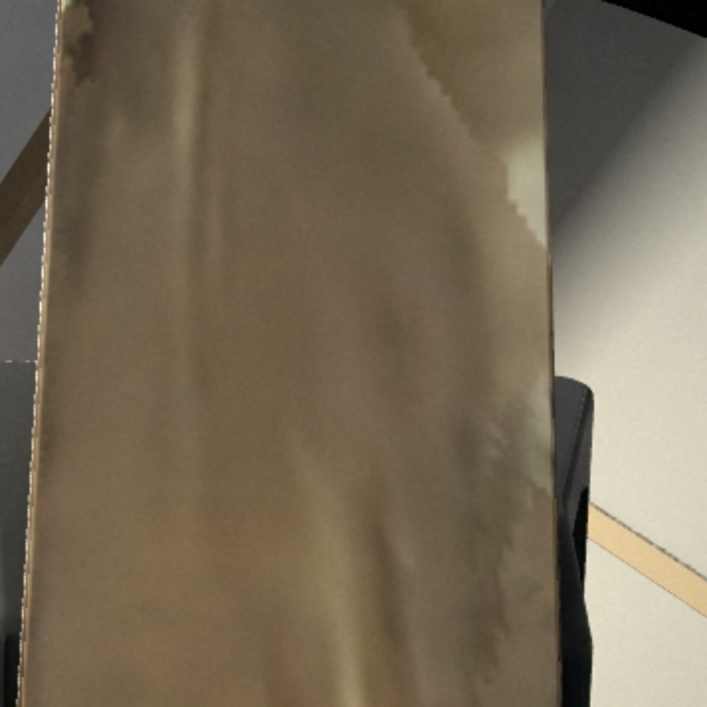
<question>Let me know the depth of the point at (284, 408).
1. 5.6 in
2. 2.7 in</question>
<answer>1</answer>
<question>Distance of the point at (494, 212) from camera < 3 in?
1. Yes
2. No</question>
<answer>2</answer>
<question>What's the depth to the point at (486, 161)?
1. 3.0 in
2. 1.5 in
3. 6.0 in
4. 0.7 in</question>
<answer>3</answer>
